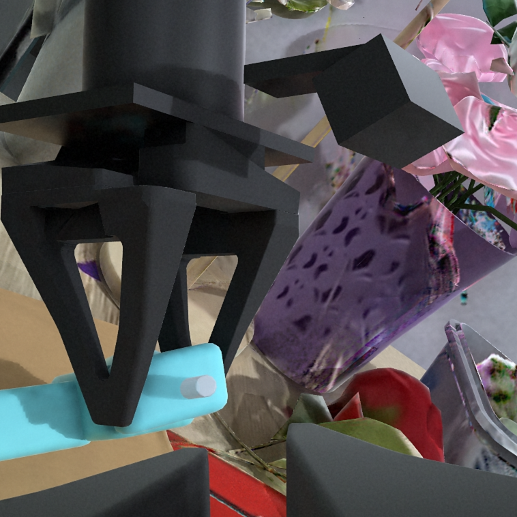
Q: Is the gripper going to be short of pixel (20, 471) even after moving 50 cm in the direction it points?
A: no
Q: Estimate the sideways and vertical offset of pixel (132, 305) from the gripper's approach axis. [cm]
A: left by 4.5 cm; down by 2.9 cm
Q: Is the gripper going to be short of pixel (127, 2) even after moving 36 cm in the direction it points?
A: no
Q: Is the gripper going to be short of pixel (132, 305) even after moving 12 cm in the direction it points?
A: yes
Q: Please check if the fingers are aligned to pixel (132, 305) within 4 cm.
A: no
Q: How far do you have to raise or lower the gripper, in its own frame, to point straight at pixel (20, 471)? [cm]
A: down by 13.0 cm
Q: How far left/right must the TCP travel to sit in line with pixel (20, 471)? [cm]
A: left by 11.5 cm
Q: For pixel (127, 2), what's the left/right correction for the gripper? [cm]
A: left by 5.0 cm
